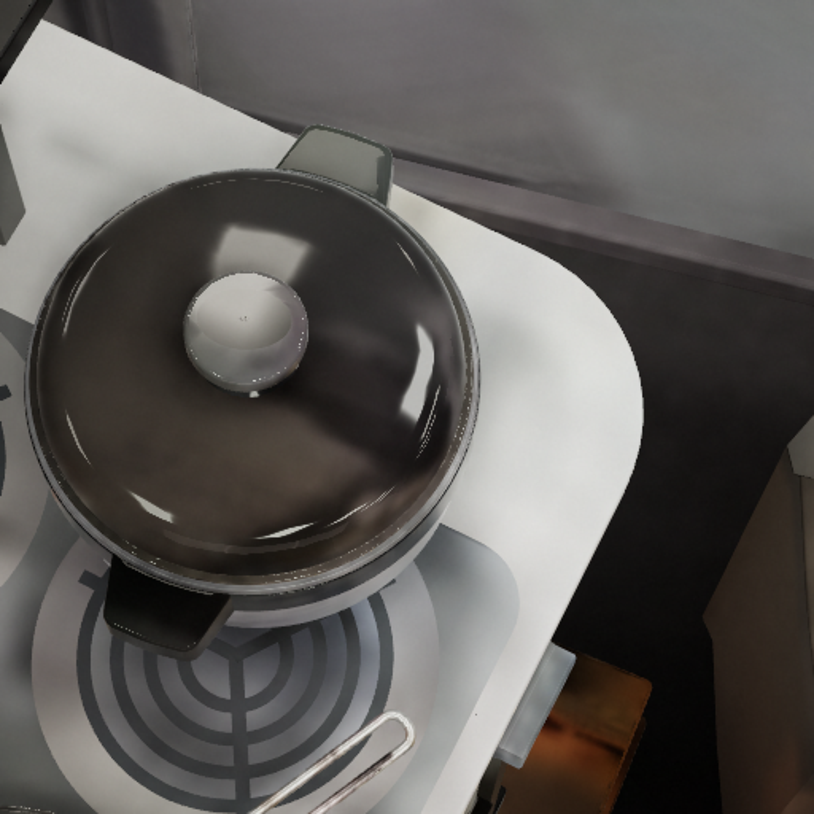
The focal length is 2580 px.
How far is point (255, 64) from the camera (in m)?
1.471
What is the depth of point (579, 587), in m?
1.648
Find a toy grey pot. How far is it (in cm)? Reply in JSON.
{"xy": [162, 603], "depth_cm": 68.4}
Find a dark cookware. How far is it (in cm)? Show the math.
Position in the image: (328, 348)
Opposite edges: (28, 376), (473, 376)
Size in pixels = 473 - 28 = 445 px
Physical size ~ 11.9 cm
Depth = focal length * physical size / size in pixels = 2580 * 11.9 / 445 = 69.0 cm
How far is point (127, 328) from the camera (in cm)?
68.9
